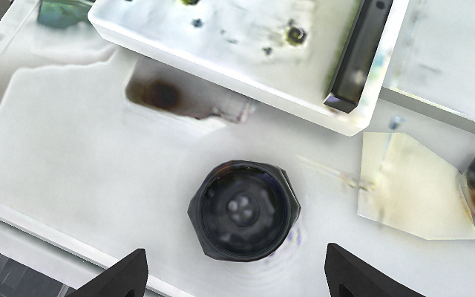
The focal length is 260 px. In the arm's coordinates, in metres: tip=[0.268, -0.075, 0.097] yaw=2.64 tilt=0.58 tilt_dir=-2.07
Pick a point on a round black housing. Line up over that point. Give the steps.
Round black housing: pixel (243, 203)
Going straight down, the gripper lands at: (235, 249)
Offset right in the image ≈ 0.004 m
Offset up in the image ≈ 0.023 m
Image right, in the arm's axes = (cos(yaw), sin(yaw)) = (cos(2.64), sin(2.64)) = (-0.877, 0.481)
Image up, in the arm's axes = (-sin(yaw), cos(yaw)) = (-0.481, -0.877)
Move = offset right × image right + offset up × image up = 0.004 × (-0.877, 0.481) + 0.023 × (-0.481, -0.877) = (-0.015, -0.018) m
Goal = tip + move = (0.268, -0.075) + (-0.015, -0.018) = (0.253, -0.093) m
Length of the move = √((-0.015)² + (-0.018)²) = 0.023 m
Already lined up (within 0.02 m)? 0.023 ≥ 0.02, so no
